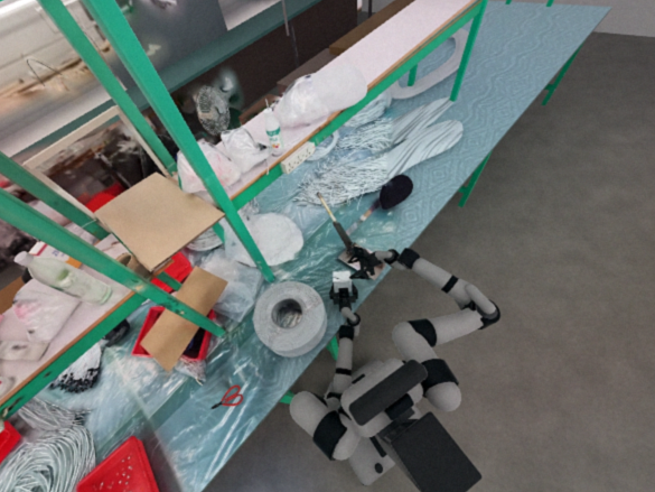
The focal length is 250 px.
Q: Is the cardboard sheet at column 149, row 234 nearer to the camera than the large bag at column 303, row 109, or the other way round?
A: cardboard sheet
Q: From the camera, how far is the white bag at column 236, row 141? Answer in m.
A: 0.940
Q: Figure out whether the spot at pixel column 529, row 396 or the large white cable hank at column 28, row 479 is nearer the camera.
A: large white cable hank at column 28, row 479
